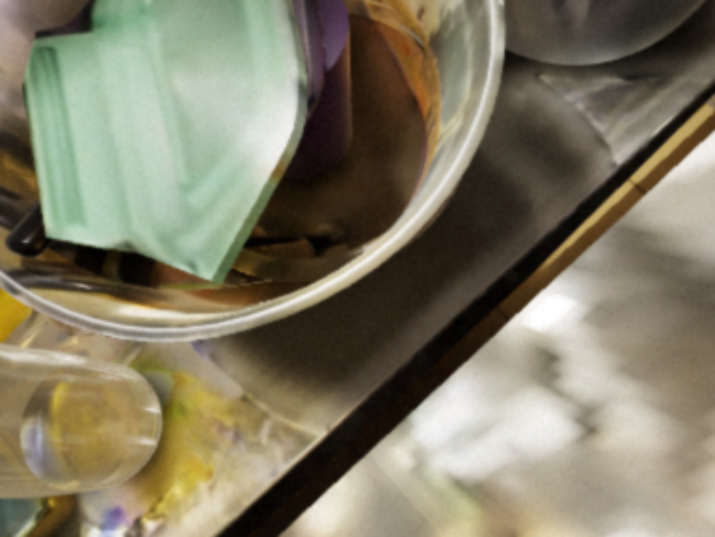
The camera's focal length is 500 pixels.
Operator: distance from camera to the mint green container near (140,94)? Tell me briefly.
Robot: Close to 193 millimetres.
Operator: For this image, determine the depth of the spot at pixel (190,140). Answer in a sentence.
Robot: I'd estimate 183 millimetres.
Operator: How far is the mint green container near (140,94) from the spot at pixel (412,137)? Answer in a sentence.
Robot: I get 144 millimetres.
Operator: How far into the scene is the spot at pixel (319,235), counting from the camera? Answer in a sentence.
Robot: The depth is 270 millimetres.
